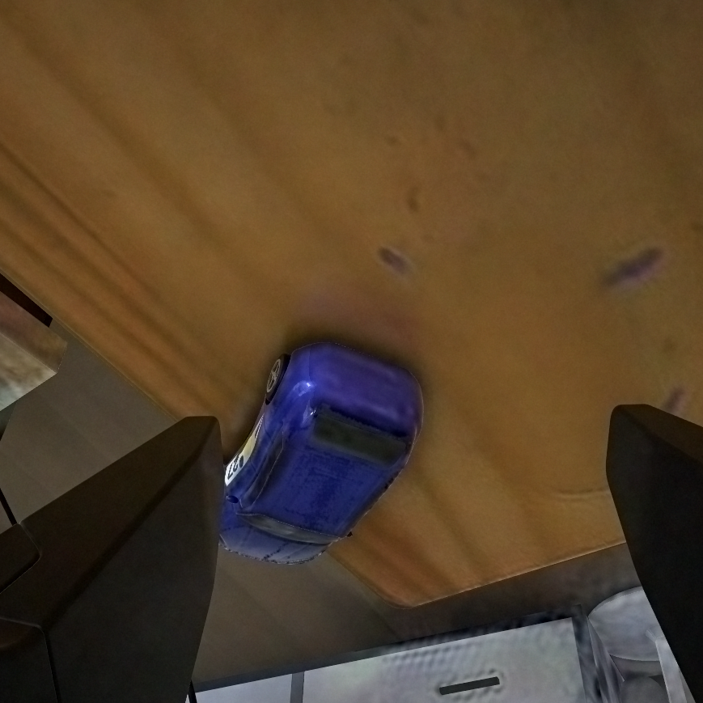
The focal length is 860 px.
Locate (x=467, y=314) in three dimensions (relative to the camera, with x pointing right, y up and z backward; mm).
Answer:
(24, 8, -176)

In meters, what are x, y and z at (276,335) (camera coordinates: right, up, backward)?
(-0.016, 0.003, -0.182)

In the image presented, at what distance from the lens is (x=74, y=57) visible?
140 mm

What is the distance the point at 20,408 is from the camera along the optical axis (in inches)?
63.38

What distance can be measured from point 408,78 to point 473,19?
0.014 meters

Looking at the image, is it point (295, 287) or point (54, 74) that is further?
point (295, 287)

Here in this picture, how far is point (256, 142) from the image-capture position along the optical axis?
0.150 metres

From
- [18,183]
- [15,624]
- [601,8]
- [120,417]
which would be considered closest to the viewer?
[15,624]

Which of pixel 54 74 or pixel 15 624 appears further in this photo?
pixel 54 74

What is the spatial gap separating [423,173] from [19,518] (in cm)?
189.2

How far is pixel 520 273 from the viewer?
0.553 ft

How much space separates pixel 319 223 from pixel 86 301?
2.07 inches

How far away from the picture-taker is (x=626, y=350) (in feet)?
0.598

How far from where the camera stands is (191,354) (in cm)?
18.7

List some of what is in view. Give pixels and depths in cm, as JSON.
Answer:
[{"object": "blue toy car", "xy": [285, 500], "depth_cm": 18.3}]

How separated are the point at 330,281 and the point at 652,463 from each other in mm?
89

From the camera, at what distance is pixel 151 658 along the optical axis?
0.079 m

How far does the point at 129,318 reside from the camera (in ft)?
0.590
